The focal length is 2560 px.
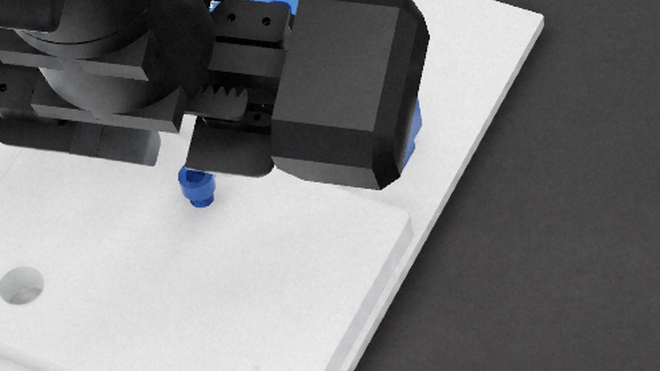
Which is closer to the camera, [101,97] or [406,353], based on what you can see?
[101,97]

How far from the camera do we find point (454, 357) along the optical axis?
2.994ft

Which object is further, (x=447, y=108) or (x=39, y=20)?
(x=447, y=108)

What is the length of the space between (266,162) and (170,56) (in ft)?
0.195

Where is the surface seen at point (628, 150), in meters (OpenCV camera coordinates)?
(0.111, -0.013, 0.957)

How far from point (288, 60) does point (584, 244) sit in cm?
16.9

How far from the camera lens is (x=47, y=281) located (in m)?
0.927

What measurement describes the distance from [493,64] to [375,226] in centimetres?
9.4

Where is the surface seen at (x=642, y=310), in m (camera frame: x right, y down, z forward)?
(0.111, 0.045, 0.915)

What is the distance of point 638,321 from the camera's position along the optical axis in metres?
0.912

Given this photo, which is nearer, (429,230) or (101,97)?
(101,97)

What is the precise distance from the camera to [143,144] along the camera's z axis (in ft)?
2.980

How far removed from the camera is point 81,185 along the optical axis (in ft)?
3.120

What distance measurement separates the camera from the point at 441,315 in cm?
92.4

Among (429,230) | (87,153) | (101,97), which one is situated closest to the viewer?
(101,97)

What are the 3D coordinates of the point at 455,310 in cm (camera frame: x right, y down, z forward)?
(4.5, 4.5, 92.4)

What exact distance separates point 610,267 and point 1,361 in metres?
0.222

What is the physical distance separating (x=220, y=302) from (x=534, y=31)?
0.172 metres

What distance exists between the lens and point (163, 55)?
79.6 cm

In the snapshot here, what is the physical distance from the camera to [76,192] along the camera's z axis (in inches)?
37.38

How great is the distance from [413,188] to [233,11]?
0.137 m

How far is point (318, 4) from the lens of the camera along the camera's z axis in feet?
2.704

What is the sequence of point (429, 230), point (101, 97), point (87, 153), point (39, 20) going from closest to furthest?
1. point (39, 20)
2. point (101, 97)
3. point (87, 153)
4. point (429, 230)
